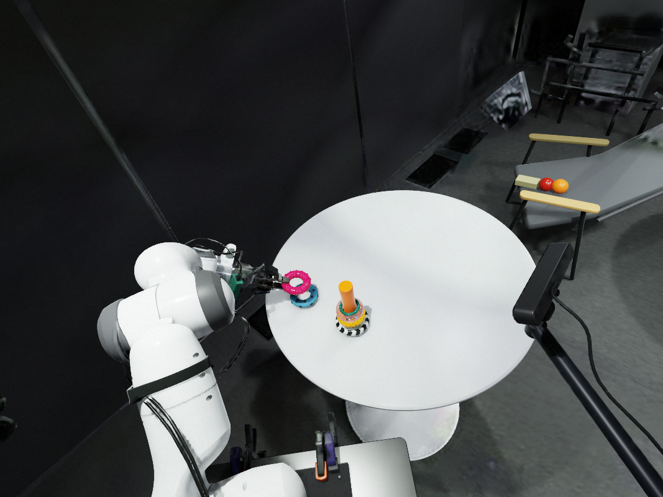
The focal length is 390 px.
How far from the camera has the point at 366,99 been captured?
2.71 meters

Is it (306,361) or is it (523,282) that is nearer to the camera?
(306,361)

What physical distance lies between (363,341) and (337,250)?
1.298 feet

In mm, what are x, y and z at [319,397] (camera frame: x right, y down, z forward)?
(-66, 836, 2166)

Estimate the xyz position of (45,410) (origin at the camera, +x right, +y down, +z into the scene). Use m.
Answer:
(-1.432, 0.814, 1.933)

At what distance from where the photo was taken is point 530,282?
0.59 m

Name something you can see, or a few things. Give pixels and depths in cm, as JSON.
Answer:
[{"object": "stacking toy post", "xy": [343, 291], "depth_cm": 106.4}, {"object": "pink ring", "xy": [306, 287], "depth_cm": 120.2}]

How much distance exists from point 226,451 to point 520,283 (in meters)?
1.71

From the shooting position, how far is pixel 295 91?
2.21 metres

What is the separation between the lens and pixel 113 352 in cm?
60.0

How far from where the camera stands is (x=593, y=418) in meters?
0.55

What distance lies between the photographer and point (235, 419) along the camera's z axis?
84.60 inches

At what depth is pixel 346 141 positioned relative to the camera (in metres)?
2.74

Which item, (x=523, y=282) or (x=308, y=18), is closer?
(x=523, y=282)

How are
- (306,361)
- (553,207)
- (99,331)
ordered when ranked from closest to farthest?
(99,331), (306,361), (553,207)

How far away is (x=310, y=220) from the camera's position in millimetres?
1570

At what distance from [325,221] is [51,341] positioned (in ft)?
4.64

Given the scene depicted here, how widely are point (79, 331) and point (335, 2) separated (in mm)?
2188
